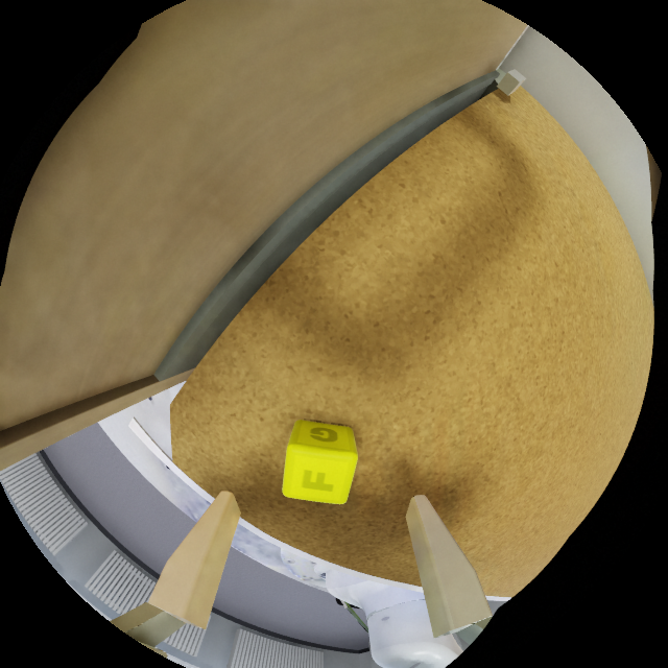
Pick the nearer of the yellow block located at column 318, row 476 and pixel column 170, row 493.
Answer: yellow block located at column 318, row 476
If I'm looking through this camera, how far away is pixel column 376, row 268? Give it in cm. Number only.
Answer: 13.5
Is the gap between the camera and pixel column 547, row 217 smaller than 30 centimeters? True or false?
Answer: True
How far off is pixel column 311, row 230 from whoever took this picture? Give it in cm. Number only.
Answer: 16.4
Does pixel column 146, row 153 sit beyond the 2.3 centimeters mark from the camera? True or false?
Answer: True
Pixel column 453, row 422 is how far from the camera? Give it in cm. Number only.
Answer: 14.2
